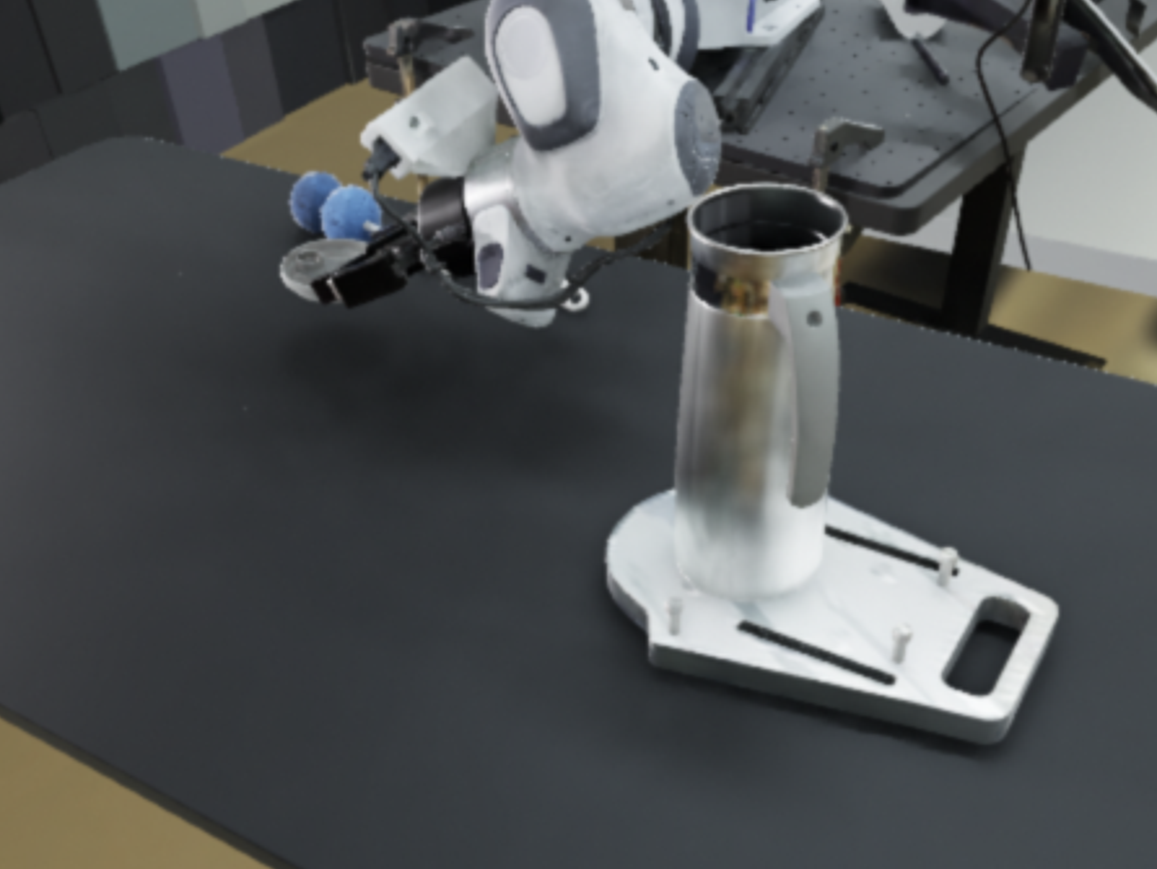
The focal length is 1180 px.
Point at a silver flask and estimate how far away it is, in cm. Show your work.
Location: (779, 494)
Edges: (748, 601), (769, 184)
Apparent size = √((769 − 748)² + (601 − 184)²) = 418 px
Real size ≈ 24.2 cm
Distance = focal length × real size ÷ apparent size = 1180 × 24.2 ÷ 418 = 68.3 cm
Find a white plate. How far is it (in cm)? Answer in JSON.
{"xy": [841, 629], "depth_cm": 71.2}
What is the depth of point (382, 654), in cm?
74.0
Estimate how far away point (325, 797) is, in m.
0.66
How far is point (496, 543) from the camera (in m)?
0.82
